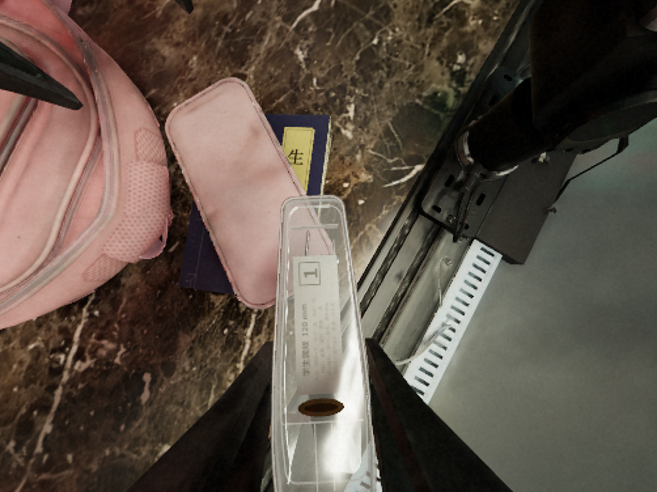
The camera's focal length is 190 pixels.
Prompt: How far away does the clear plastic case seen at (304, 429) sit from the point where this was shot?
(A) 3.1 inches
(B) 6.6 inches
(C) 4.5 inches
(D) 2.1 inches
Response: A

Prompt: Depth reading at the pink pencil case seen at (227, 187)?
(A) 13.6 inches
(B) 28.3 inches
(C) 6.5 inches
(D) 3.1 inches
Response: C

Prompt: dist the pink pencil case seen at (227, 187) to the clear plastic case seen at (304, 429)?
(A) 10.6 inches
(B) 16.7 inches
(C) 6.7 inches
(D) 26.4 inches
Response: C

